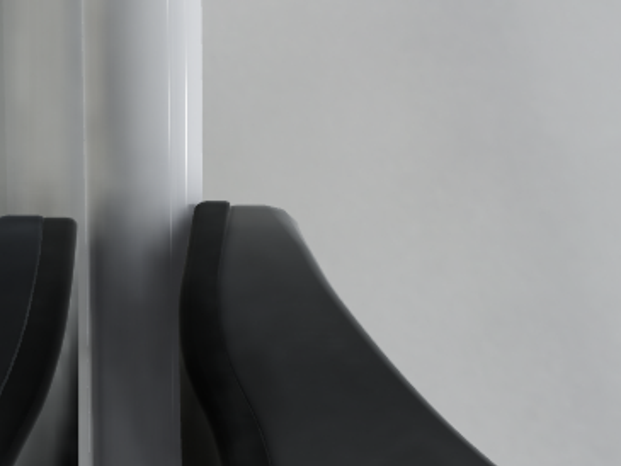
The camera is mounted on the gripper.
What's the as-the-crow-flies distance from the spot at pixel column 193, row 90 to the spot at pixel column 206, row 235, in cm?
1.1cm.
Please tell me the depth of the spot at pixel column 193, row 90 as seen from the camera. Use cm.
12.4cm.
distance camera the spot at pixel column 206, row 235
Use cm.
11.7cm.
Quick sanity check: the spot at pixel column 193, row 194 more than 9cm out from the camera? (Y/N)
Y.
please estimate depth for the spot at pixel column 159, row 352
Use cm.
12.7cm.
